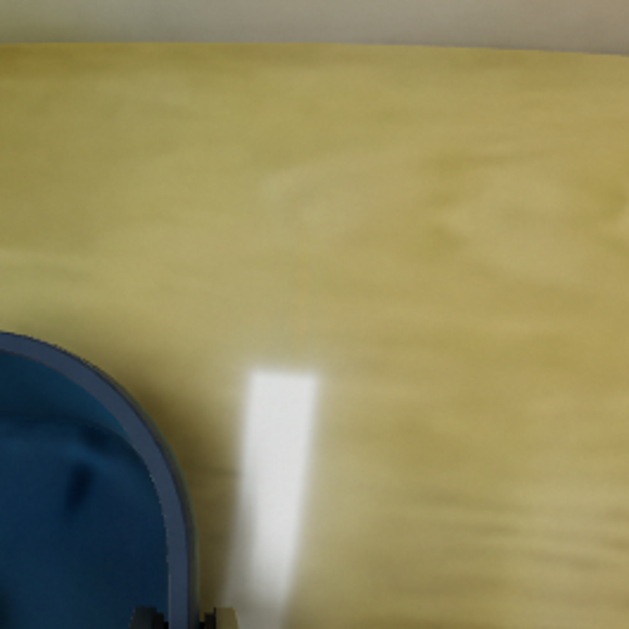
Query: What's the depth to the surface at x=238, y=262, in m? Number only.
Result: 0.218
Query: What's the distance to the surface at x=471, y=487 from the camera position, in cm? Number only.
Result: 20.0
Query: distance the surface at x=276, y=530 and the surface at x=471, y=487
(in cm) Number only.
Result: 5.5
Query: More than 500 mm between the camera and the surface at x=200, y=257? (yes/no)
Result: No
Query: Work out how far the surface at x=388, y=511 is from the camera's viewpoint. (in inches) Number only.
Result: 7.9
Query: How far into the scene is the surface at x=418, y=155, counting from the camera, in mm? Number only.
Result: 222
